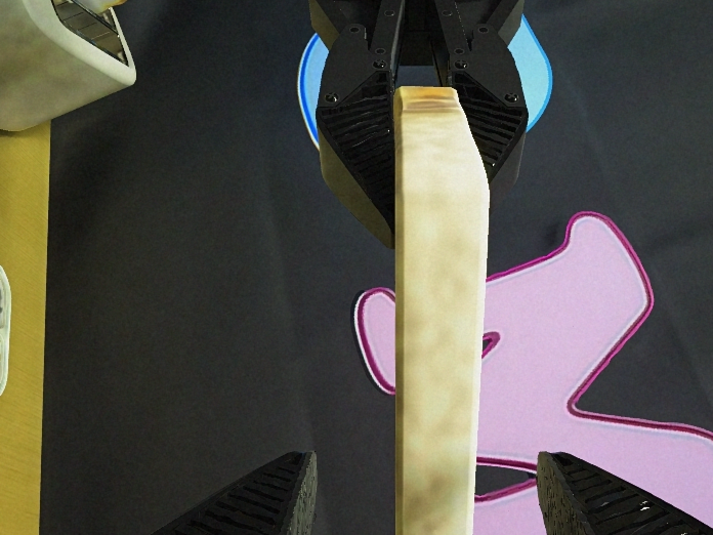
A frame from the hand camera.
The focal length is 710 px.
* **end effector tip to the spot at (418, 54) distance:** 20.6 cm
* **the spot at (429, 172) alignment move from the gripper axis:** right 0.0 cm, up 6.1 cm
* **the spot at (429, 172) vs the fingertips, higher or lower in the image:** higher
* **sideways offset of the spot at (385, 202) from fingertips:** left 0.9 cm
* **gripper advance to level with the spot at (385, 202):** 8.0 cm
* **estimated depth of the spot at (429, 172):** 13.8 cm
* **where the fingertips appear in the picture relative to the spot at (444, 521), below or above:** above
